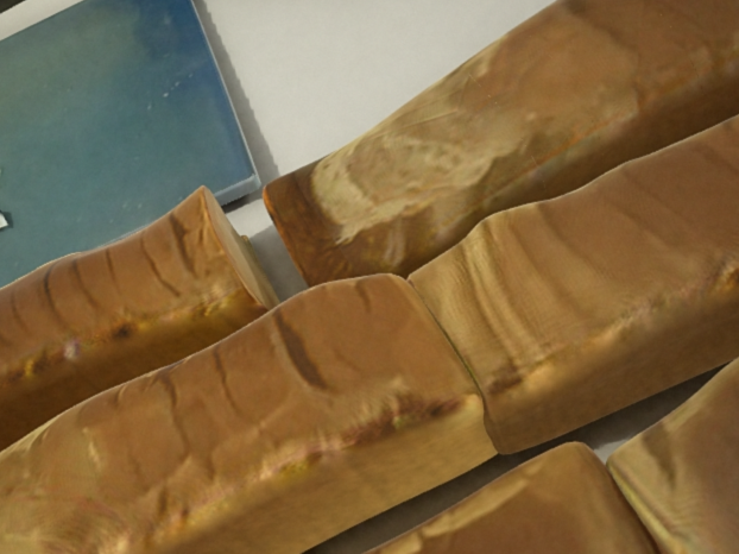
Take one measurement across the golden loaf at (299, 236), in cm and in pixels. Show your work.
Actual span ~ 2.4 cm
Edge pixels: (285, 245), (322, 223)
Span in pixels = sqrt((322 - 285)**2 + (245 - 223)**2) = 43 px
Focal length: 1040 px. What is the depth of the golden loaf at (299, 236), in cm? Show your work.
Depth = focal length * actual span / span in pixels = 1040 * 2.4 / 43 = 58.0 cm
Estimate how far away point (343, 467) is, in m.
0.447
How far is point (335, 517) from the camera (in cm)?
48.4
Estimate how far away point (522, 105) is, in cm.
51.9
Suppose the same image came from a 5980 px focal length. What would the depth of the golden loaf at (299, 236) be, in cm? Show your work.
Depth = focal length * actual span / span in pixels = 5980 * 2.4 / 43 = 333.8 cm
